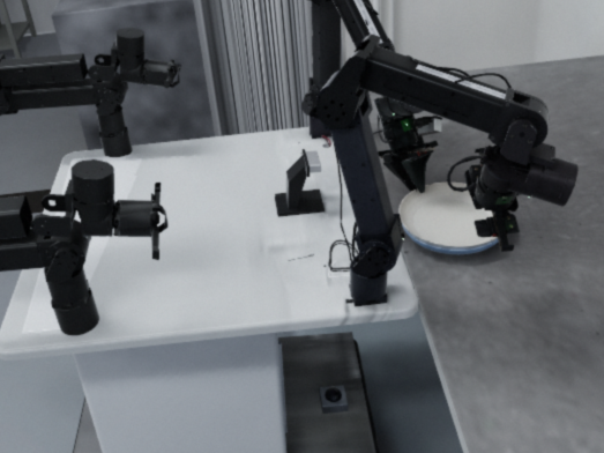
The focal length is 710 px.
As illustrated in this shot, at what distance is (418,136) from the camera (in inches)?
55.34

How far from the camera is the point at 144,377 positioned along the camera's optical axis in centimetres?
141.8

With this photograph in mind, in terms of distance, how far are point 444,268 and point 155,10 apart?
2054 mm

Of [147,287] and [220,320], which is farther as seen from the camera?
[147,287]

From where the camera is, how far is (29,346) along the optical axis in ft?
3.838

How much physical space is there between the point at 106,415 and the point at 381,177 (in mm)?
792

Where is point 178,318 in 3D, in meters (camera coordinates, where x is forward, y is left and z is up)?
(1.207, 0.211, -0.156)

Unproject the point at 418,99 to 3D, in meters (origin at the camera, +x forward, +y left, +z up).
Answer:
(0.970, -0.157, 0.172)

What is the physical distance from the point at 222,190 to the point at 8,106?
533 millimetres

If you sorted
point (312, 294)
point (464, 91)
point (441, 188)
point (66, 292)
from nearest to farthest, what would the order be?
point (464, 91) → point (66, 292) → point (312, 294) → point (441, 188)

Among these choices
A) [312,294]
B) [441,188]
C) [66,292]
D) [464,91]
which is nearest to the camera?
[464,91]

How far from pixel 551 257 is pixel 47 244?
85.7 centimetres

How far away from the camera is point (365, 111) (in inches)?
40.89

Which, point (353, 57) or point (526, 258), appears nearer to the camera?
point (353, 57)

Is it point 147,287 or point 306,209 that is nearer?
point 147,287

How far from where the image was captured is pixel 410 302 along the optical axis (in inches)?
47.71

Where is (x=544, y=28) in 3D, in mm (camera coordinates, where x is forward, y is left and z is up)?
(2515, -842, 692)

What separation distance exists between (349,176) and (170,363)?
57.9cm

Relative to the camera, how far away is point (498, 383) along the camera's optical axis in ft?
3.505

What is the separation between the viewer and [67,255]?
108.4cm

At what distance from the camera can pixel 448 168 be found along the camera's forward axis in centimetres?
155.6

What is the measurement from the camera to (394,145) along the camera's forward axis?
1388 mm

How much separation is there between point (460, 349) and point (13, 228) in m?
0.710
